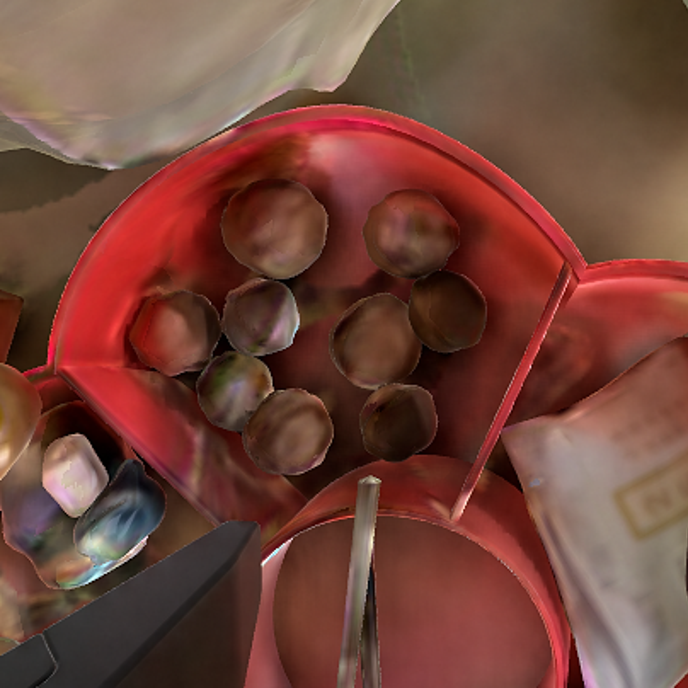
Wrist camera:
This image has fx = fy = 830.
how far up or down should you move the gripper, in its own frame, to line up on the spot at pixel (259, 310)?
Answer:
Up 0.002 m
Give the horizontal offset in the image from the fingertips to the walnut at (249, 331).
1. right 0.054 m
2. left 0.054 m
Answer:
2.
Still short of the spot at pixel (259, 310) after the jaws advance 0.2 m straight ahead?
1. No
2. Yes
Answer:
1.
Which way should the end effector shift to line up with the spot at pixel (160, 164), left or right?
1. right
2. left
Answer:
2.
